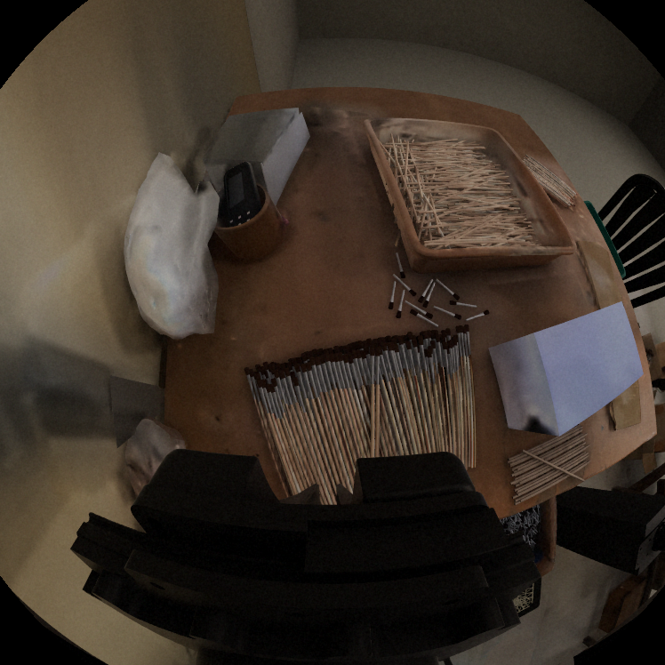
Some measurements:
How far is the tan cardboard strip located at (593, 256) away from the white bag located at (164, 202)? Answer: Roughly 72.9 centimetres.
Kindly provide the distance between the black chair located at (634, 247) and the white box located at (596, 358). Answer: Around 96.9 centimetres.
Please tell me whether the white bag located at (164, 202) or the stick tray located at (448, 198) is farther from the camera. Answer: The more distant is the stick tray.
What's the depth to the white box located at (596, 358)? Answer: 23.4 centimetres, roughly.
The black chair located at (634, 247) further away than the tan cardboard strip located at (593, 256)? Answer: Yes
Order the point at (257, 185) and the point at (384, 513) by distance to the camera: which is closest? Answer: Going with the point at (384, 513).
